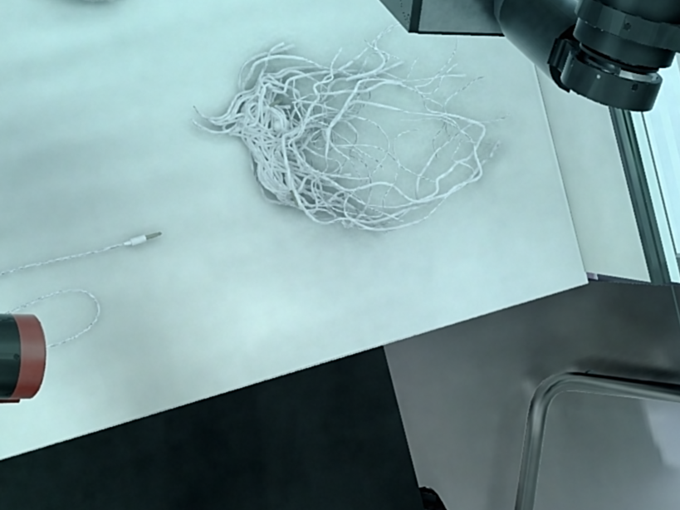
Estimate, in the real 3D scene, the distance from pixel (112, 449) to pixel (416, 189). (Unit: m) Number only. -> 0.599
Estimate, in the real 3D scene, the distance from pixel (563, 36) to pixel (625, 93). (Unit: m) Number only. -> 0.061
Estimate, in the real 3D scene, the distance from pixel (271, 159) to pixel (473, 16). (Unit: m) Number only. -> 0.372
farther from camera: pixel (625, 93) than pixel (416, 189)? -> no
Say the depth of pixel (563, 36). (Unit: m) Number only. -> 0.754
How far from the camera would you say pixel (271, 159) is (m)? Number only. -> 1.184
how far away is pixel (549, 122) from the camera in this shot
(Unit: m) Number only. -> 1.266
